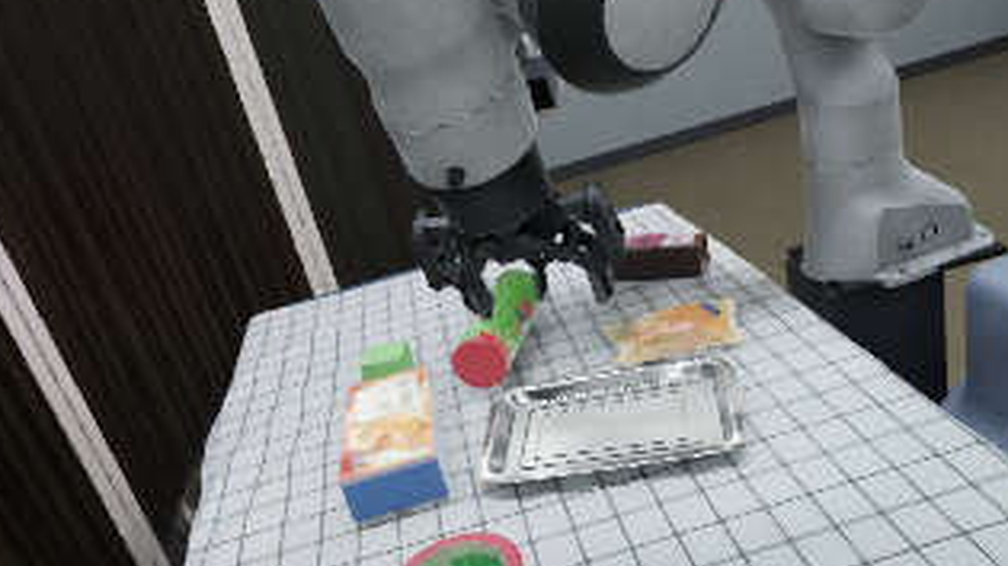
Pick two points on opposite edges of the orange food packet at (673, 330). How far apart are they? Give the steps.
Physical size ~ 13.9 cm
Edge pixels: (618, 343), (735, 317)
Apparent size = sqrt((735 - 618)**2 + (343 - 317)**2) = 120 px
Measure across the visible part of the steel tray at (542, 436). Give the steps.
Physical size ~ 25.5 cm
Edge pixels: (483, 439), (738, 400)
Apparent size = sqrt((738 - 483)**2 + (439 - 400)**2) = 258 px
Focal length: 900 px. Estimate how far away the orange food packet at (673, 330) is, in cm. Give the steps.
Distance = focal length * physical size / apparent size = 900 * 13.9 / 120 = 104.2 cm
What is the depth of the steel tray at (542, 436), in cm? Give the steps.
Distance = focal length * physical size / apparent size = 900 * 25.5 / 258 = 89.0 cm
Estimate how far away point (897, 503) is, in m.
0.70
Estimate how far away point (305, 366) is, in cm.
123.2
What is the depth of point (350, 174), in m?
1.84
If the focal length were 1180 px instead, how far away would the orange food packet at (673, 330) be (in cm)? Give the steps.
Distance = focal length * physical size / apparent size = 1180 * 13.9 / 120 = 136.7 cm
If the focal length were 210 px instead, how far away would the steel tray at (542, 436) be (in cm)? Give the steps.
Distance = focal length * physical size / apparent size = 210 * 25.5 / 258 = 20.8 cm
